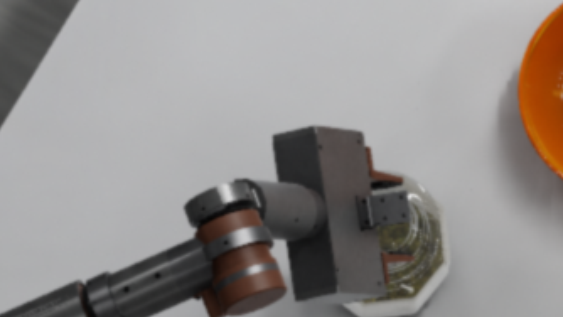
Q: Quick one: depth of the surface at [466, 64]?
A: 4.36 m
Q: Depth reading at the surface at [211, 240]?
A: 3.85 m
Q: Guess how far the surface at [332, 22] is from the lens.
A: 4.37 m
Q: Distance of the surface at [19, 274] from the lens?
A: 4.34 m
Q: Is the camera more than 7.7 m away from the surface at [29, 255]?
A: nope
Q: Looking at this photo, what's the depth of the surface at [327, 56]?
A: 4.37 m
